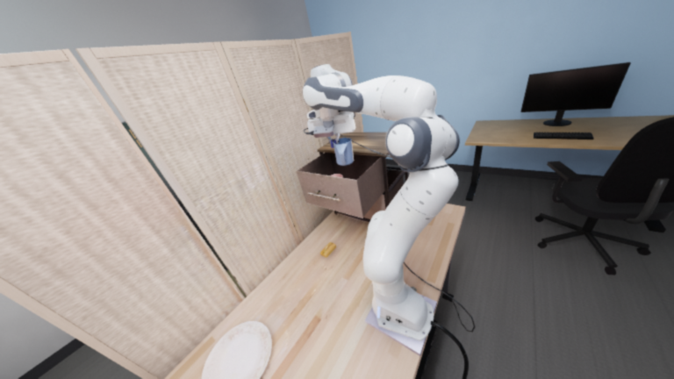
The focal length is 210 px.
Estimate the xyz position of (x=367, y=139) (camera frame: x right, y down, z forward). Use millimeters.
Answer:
(171, -280, 1179)

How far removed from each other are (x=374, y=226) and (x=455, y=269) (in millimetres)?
1511

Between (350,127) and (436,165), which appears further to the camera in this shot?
(350,127)

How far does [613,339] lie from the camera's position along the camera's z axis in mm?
1195

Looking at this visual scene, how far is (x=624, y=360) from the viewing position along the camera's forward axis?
44.07 inches

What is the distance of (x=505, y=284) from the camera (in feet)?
5.15

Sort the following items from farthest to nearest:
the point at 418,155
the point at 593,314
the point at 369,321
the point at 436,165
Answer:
1. the point at 593,314
2. the point at 369,321
3. the point at 436,165
4. the point at 418,155

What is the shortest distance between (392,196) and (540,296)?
52.47 inches

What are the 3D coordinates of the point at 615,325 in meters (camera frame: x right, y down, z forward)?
(1.668, 0.812, 1.248)

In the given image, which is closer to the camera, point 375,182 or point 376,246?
point 376,246

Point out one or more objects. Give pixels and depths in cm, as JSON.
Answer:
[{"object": "blue cup", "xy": [345, 158], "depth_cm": 89.4}]

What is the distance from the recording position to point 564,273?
155.4cm

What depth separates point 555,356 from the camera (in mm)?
1183

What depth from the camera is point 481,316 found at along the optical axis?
1.43 metres

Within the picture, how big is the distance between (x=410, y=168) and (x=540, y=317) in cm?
169.7

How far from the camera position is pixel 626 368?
109.4 centimetres

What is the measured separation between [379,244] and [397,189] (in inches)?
29.11

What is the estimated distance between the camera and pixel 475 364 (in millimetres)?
1223
